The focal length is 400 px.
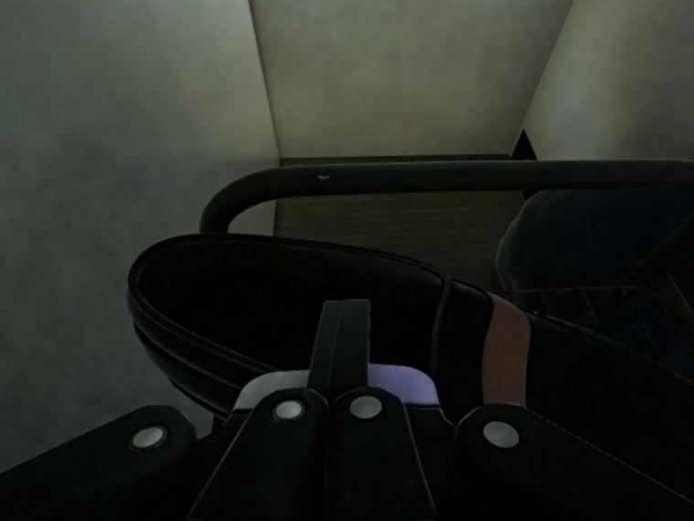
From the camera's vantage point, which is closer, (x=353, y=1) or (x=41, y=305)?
(x=41, y=305)

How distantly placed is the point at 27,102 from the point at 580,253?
1.701ft

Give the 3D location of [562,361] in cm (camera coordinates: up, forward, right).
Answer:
(-4.3, 17.1, 9.3)

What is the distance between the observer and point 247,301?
8.82 inches

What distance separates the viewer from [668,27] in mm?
490

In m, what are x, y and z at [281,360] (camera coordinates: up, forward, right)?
(-0.049, 0.208, -0.032)

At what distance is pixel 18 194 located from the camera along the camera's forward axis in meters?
0.20

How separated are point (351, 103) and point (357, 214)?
9.98 inches

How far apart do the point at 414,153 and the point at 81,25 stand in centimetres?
86.7

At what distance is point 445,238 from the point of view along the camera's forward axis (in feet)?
2.95

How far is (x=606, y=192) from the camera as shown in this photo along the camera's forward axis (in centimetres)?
46.8

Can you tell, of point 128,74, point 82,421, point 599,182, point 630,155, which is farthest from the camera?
point 630,155

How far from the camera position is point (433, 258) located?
874 millimetres

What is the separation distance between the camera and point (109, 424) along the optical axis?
6.1cm

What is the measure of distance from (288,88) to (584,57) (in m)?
0.59

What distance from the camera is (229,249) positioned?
194 millimetres

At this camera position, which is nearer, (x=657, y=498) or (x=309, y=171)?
(x=657, y=498)

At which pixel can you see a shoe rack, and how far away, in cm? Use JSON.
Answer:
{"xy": [688, 238], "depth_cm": 22.8}
